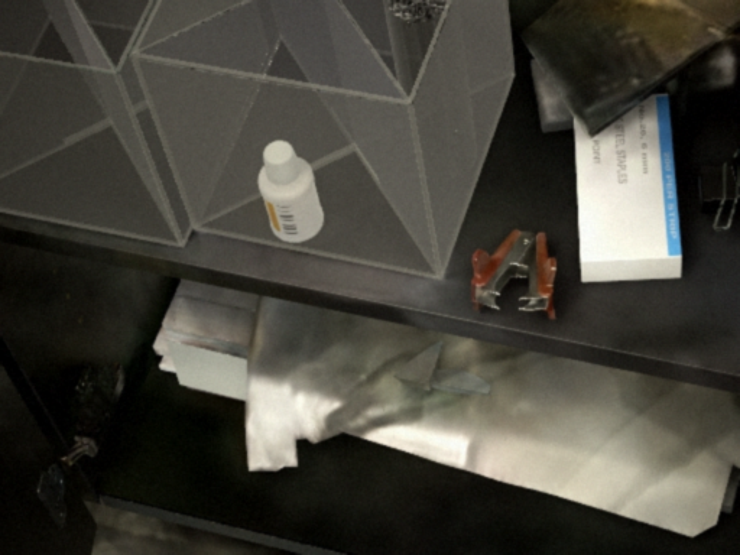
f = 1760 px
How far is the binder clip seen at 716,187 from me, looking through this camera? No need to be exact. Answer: Somewhere near 96 centimetres.
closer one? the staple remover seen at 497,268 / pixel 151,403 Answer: The staple remover seen at 497,268 is closest.
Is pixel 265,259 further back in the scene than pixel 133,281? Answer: nope
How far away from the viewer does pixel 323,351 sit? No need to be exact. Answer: Roughly 129 centimetres.
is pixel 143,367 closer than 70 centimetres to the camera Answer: nope
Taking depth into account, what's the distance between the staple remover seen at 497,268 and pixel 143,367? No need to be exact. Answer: Around 51 centimetres, point to point.
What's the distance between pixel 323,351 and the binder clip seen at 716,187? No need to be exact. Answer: Just about 41 centimetres.
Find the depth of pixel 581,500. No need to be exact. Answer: Depth: 126 centimetres.
